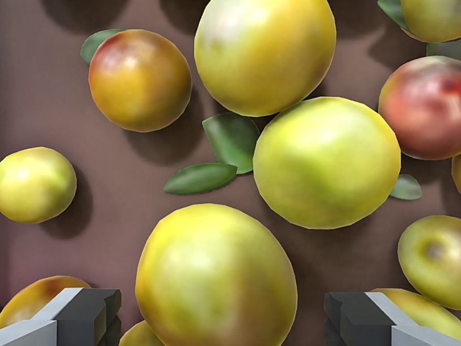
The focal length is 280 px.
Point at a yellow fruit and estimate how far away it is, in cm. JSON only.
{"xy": [226, 310], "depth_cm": 7.1}
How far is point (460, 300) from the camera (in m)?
0.083
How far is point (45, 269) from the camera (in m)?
0.120
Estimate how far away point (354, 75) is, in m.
0.110
